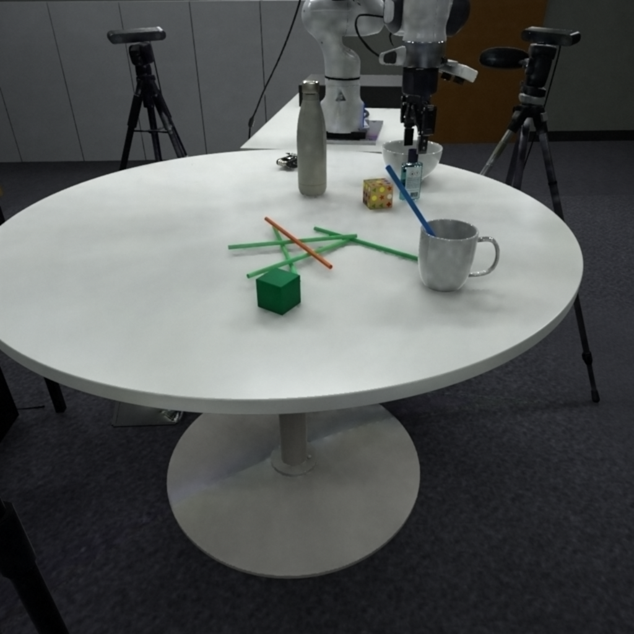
how far away is the spot at pixel column 419, row 366 from the camera in this shot
I need it in cm. A rough figure will do. Just the number.

68

Check whether the distance from the camera to the patterned cube near column 376, row 197 exceeds 300 cm. (Y/N)

N

How far into the scene is the grey mug near column 445, row 270, counting from the camera in cm? A rough figure will do. Just the number.

82

Tell me how far into the scene the green cube near column 277, row 296 sits, measured from the camera. I need it in cm. A rough figure will do. Just the number.

78

Depth reading at the blue straw near column 419, row 215 in cm? A rough figure will do. Just the number.

79

How far off is the spot at pixel column 220, row 330 from whoever took this picture in cm? A rough figure will do. Just the number.

76

